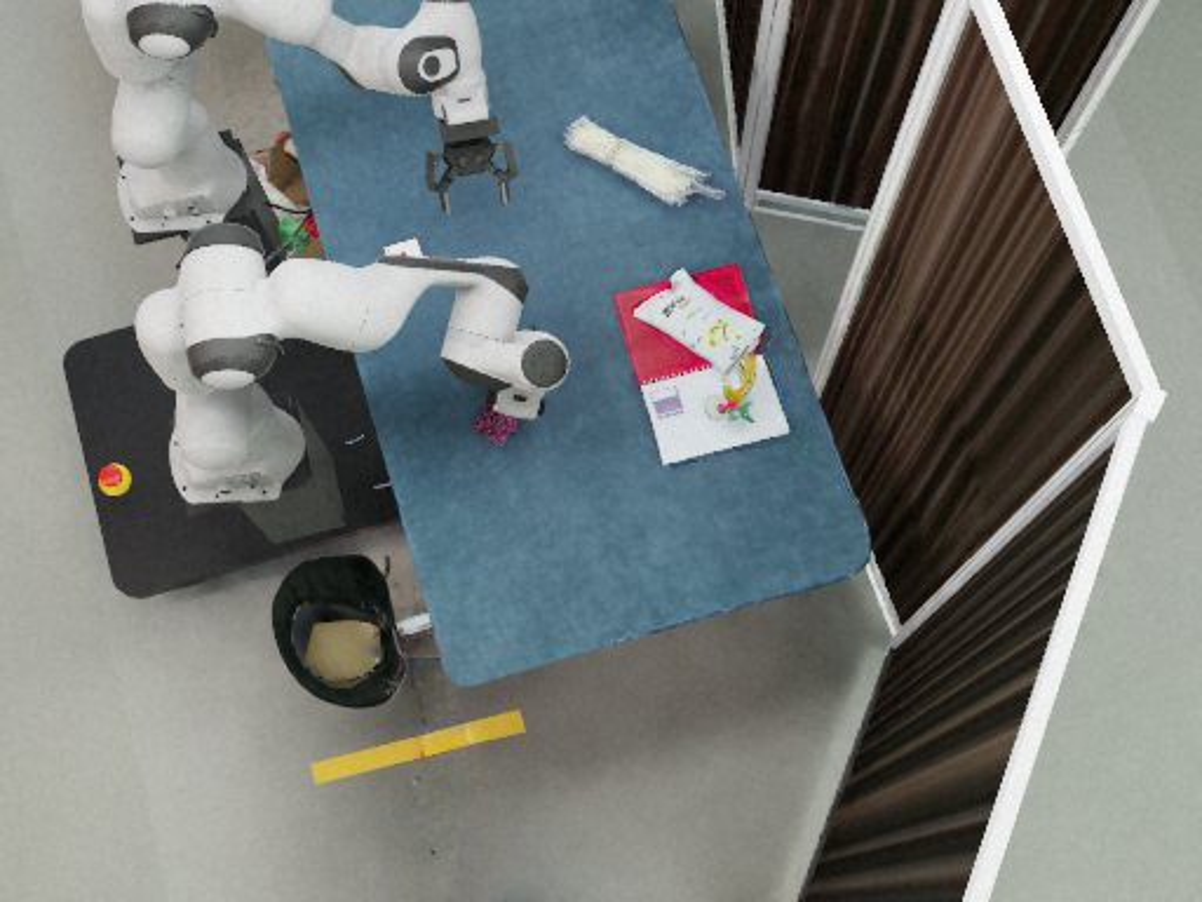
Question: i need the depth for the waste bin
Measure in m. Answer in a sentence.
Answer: I'd say 3.25m.

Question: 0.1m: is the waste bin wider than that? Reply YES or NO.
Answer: YES

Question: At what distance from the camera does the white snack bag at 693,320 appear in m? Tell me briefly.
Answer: 2.81m or so.

